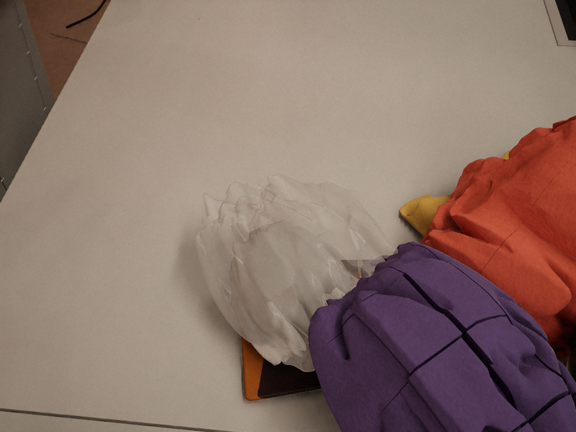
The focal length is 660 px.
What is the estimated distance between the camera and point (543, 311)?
44.3 centimetres

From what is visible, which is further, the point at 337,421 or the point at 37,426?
the point at 37,426

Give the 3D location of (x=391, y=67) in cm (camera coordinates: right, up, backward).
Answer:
(11.6, 16.6, -73.8)

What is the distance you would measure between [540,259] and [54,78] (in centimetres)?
180.8

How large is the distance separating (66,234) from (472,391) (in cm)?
36.8

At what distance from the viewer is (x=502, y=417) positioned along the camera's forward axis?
1.155 ft

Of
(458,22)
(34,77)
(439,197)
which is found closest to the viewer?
(439,197)

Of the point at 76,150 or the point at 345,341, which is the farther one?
the point at 76,150

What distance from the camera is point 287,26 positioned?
79.5 cm

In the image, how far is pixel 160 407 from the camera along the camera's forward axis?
461mm

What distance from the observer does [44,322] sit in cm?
50.8

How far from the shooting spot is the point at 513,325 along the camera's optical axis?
15.42 inches

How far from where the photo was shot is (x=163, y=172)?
62.1 centimetres

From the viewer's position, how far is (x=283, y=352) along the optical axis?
46.4cm

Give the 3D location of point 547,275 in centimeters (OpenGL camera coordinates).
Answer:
(17.3, -4.0, -44.0)

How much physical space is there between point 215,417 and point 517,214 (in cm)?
25.4

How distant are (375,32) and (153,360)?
48.8 centimetres
